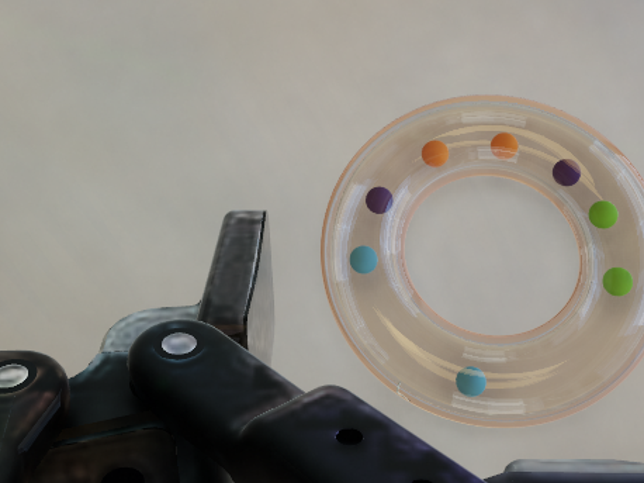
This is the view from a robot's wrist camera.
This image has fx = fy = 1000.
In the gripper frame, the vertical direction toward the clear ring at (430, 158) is down.
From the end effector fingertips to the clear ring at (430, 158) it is 78 mm.
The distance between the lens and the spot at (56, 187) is 274 mm.
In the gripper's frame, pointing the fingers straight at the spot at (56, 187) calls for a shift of 109 mm to the left and 37 mm down.
